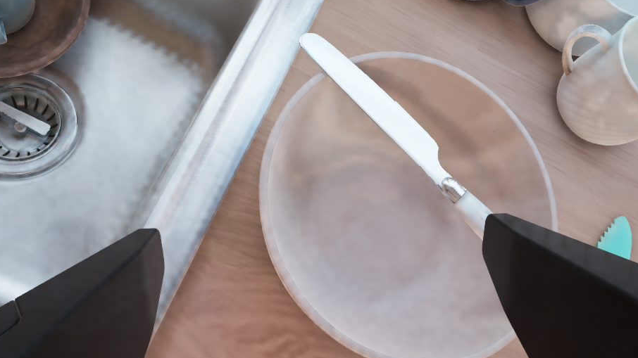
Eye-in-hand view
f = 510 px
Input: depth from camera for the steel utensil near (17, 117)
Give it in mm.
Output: 529 millimeters
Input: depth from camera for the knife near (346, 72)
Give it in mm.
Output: 313 millimeters
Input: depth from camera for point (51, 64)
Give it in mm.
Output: 545 millimeters
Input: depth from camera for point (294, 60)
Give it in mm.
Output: 407 millimeters
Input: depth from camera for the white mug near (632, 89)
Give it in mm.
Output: 385 millimeters
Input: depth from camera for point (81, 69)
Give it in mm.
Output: 551 millimeters
